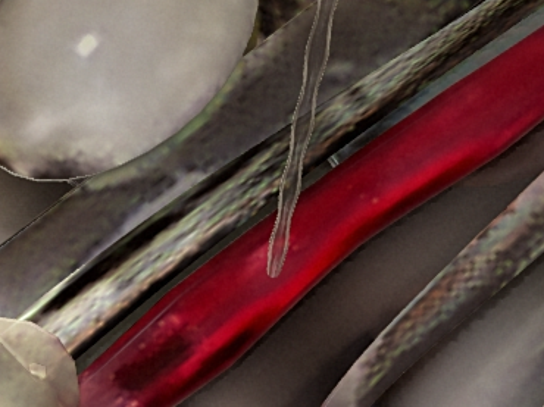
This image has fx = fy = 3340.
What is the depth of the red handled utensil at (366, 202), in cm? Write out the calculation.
True span ≈ 1.2 cm
Edge pixels: (336, 165), (385, 227)
Span in pixels = sqrt((385 - 336)^2 + (227 - 165)^2) = 79 px
Distance from the camera = focal length * true span / span in pixels = 3340 * 1.2 / 79 = 50.7 cm
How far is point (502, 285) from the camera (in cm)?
51.8
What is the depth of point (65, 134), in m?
0.52
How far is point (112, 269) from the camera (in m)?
0.52
